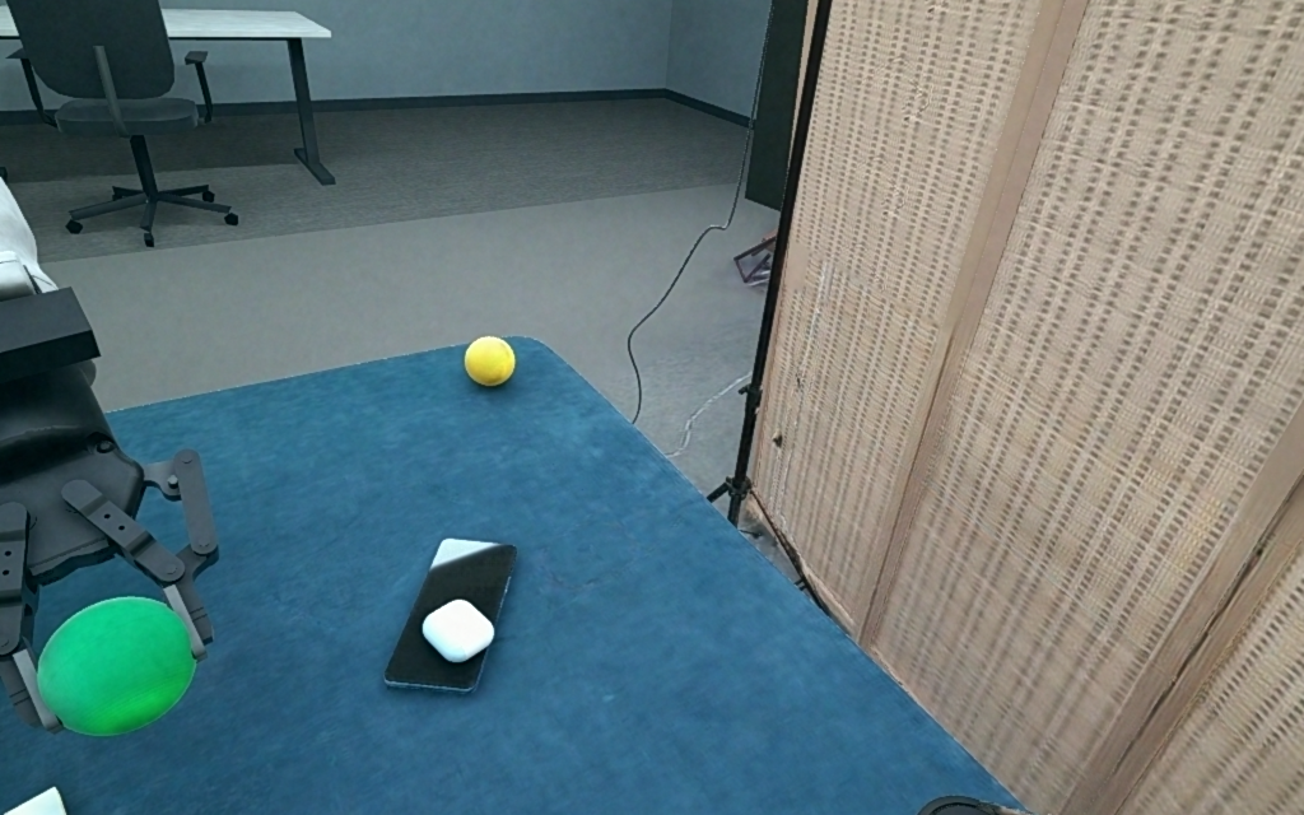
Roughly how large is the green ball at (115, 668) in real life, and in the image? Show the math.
Physical size ~ 6.1 cm
Opposite edges: (94, 604), (136, 729)
Apparent size = sqrt((136 - 94)**2 + (729 - 604)**2) = 132 px
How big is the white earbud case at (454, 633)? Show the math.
Physical size ~ 4.3 cm
Opposite edges: (438, 649), (478, 612)
Apparent size = sqrt((478 - 438)**2 + (649 - 612)**2) = 54 px
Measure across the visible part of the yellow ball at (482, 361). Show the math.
Physical size ~ 6.1 cm
Opposite edges: (465, 361), (514, 361)
Apparent size = 514 - 465 = 49 px
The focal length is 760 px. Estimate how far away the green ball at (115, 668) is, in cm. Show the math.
Distance from the camera = focal length * physical size / apparent size = 760 * 6.1 / 132 = 35.1 cm
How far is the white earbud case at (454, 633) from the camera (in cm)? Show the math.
Distance from the camera = focal length * physical size / apparent size = 760 * 4.3 / 54 = 60.5 cm
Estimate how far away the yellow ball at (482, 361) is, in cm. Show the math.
Distance from the camera = focal length * physical size / apparent size = 760 * 6.1 / 49 = 94.6 cm
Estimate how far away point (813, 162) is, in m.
1.45
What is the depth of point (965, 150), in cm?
112.5
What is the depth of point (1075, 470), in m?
1.04
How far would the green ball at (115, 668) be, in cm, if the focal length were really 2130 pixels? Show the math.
Distance from the camera = focal length * physical size / apparent size = 2130 * 6.1 / 132 = 98.4 cm
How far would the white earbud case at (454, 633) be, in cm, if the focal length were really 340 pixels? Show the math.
Distance from the camera = focal length * physical size / apparent size = 340 * 4.3 / 54 = 27.1 cm
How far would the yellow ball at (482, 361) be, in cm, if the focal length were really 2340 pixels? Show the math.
Distance from the camera = focal length * physical size / apparent size = 2340 * 6.1 / 49 = 291.3 cm
